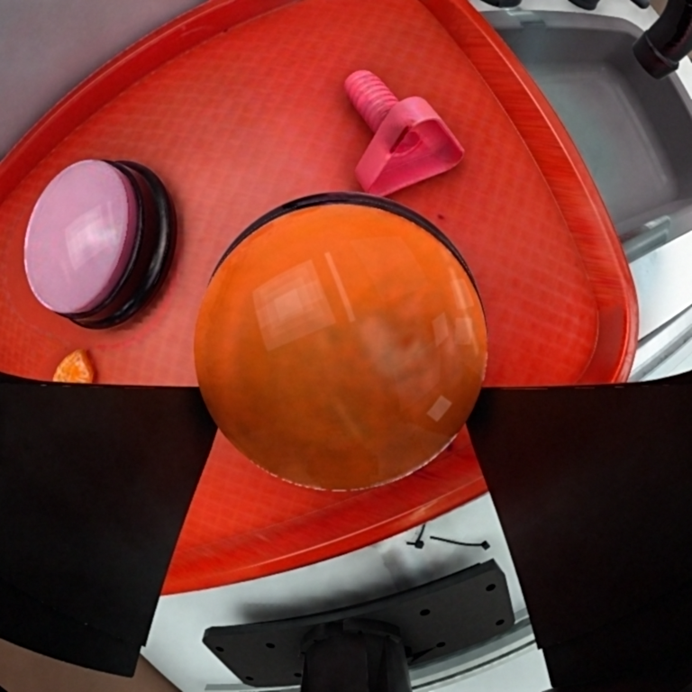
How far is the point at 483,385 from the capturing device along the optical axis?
155 mm

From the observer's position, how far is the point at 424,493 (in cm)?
14.9

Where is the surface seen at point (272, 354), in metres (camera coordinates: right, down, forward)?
(-0.015, 0.002, 0.071)

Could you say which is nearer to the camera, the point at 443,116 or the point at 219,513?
the point at 443,116

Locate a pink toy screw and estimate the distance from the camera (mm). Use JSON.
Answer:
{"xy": [417, 153], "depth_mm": 139}

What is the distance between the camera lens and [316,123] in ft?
0.471

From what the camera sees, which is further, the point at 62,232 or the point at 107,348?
the point at 107,348

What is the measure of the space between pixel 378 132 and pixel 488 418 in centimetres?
10.5

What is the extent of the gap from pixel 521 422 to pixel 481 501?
16.1cm

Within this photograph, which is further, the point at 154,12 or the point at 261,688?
the point at 261,688

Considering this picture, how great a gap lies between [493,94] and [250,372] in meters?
0.181

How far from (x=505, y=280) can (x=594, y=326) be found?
59mm

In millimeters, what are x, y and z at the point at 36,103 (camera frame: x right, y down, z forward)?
(-185, -145, 115)

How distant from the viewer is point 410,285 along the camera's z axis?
0.233ft

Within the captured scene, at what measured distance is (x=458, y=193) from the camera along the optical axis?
146 mm

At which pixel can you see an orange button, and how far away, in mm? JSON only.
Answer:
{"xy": [352, 311], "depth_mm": 70}

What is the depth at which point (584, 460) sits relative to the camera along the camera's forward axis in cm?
4.5

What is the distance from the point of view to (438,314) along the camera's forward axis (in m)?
0.073

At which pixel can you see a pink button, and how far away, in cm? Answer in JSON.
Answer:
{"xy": [84, 221], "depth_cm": 11.0}

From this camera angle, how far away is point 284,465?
0.082 meters
